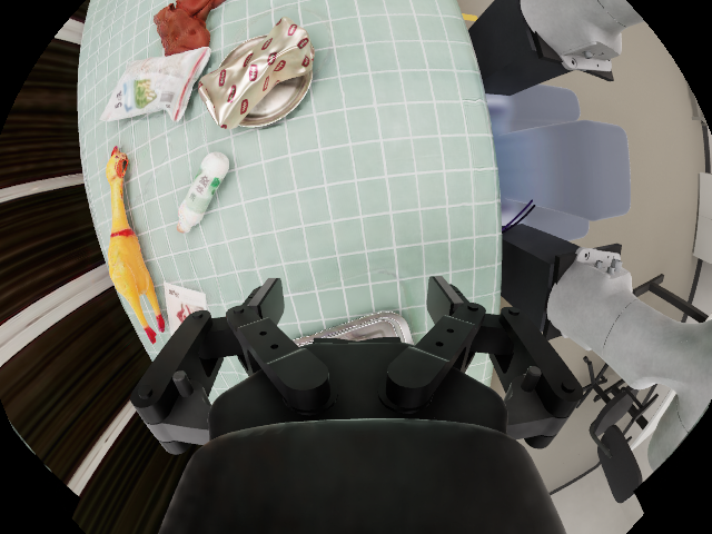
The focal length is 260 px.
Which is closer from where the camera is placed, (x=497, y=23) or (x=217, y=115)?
(x=217, y=115)

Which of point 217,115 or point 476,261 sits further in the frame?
point 476,261

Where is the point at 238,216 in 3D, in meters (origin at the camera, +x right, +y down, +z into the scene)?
(-0.161, -0.070, 0.331)

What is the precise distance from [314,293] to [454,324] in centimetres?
30.1

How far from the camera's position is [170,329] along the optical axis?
1.297 ft

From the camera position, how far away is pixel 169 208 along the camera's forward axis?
32.5cm

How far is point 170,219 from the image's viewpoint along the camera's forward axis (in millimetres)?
331

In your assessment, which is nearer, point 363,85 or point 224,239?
point 363,85

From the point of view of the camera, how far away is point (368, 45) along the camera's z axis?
0.835ft

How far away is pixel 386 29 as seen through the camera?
24.5cm

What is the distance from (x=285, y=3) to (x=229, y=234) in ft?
1.152

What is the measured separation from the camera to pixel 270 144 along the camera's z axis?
300 mm

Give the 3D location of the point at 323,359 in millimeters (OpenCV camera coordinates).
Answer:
(-10, 29, 78)

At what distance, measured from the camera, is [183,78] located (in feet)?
0.775

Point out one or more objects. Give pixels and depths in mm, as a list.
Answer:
- orange rubber chicken (131,280): 293 mm
- white snack bag (172,82): 232 mm
- white green bottle (206,184): 284 mm
- foil package (266,62): 208 mm

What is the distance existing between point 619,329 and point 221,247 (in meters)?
0.578

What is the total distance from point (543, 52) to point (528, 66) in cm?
9.0

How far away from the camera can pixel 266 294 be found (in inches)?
4.81
